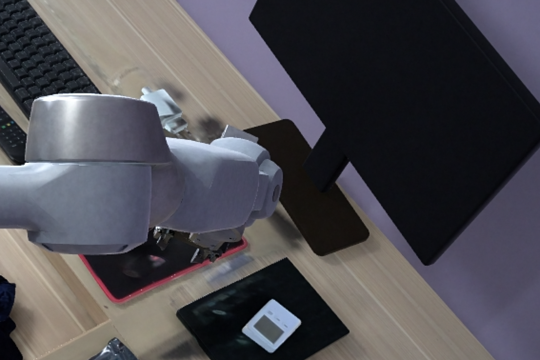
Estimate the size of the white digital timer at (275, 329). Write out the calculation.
Real size ≈ 5.3 cm
Edge pixels: (257, 312), (285, 339)
Size in the image = √((285 − 257)² + (339 − 312)²) = 39 px
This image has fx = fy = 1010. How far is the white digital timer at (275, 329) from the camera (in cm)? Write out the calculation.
Depth = focal length × real size / size in the image = 1010 × 5.3 / 39 = 137.3 cm
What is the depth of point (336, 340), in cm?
142.3
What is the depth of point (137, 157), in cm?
70.5
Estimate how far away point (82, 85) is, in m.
1.524
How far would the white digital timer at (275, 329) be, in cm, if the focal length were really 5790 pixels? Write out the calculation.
Depth = focal length × real size / size in the image = 5790 × 5.3 / 39 = 786.8 cm
